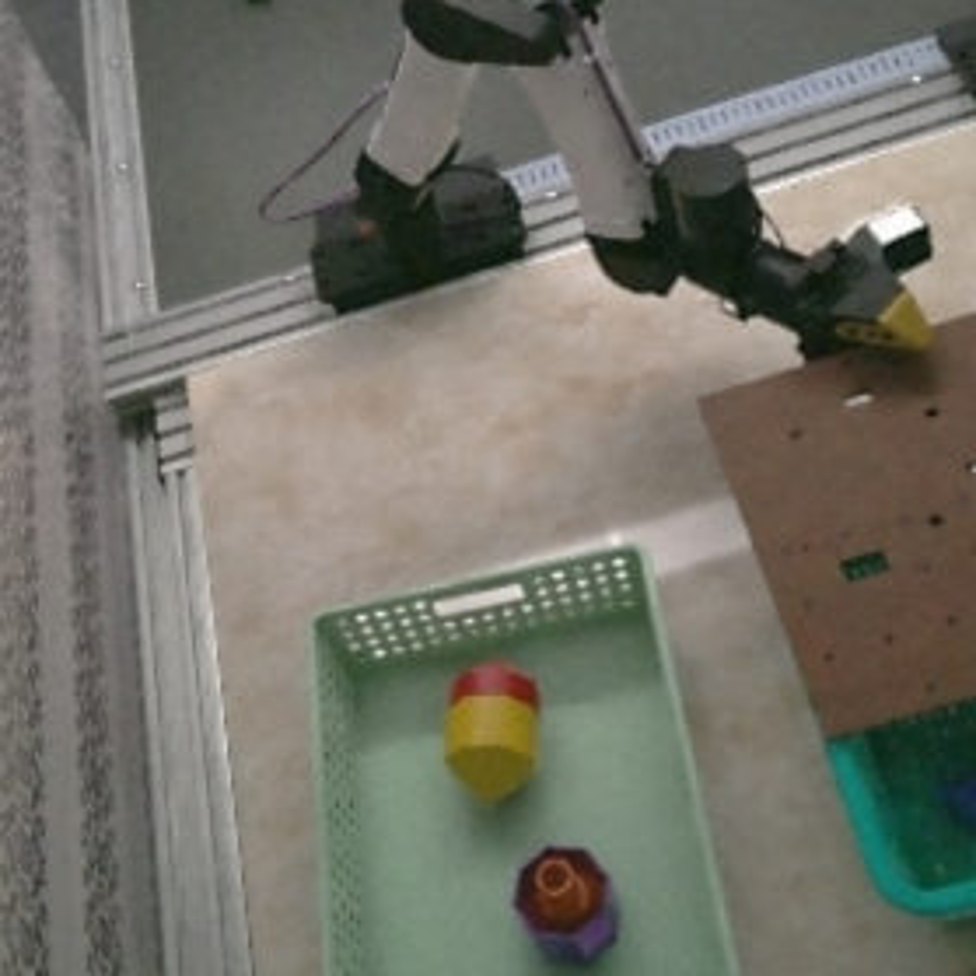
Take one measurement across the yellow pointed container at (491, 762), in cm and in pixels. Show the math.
Real size ≈ 7.2 cm
Edge pixels: (491, 696), (491, 804)
Size in the image = 804 - 696 = 108 px
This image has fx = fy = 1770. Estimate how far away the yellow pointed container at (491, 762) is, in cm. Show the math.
Distance from the camera = focal length * real size / size in the image = 1770 * 7.2 / 108 = 118.0 cm
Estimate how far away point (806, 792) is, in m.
1.193
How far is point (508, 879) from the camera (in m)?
1.205
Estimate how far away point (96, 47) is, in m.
2.030
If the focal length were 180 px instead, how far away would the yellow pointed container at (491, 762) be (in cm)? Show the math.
Distance from the camera = focal length * real size / size in the image = 180 * 7.2 / 108 = 12.0 cm
